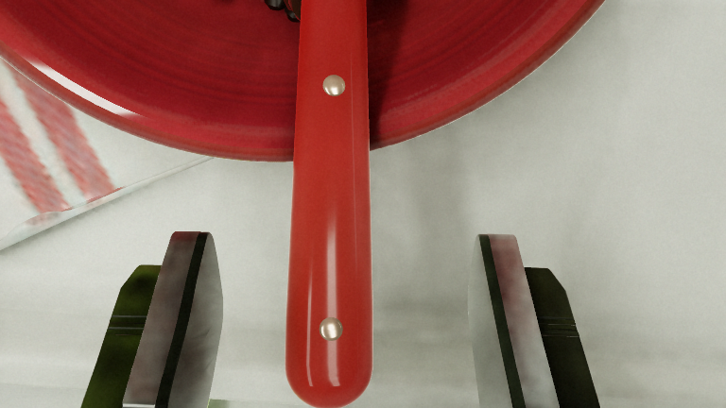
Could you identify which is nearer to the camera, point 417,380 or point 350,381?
point 350,381

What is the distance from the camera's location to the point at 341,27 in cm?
15.9

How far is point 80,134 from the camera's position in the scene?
21.8cm

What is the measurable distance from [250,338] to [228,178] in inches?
1.96

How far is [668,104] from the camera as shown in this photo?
22.6 cm

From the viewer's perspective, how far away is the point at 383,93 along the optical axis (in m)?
0.17

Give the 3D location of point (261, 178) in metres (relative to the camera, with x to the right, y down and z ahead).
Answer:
(-0.031, -0.008, 0.231)

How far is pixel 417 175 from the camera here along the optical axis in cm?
23.2

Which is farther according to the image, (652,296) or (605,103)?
(652,296)

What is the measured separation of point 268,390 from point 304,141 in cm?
10.1

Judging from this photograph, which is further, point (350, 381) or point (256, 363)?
point (256, 363)

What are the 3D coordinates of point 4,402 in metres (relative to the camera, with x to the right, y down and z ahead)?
(-0.123, 0.068, 0.264)

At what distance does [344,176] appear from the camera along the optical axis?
154 millimetres

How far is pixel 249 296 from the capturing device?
0.24 m

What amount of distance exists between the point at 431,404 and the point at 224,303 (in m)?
0.07

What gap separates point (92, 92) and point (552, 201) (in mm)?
139

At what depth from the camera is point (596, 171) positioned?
232mm
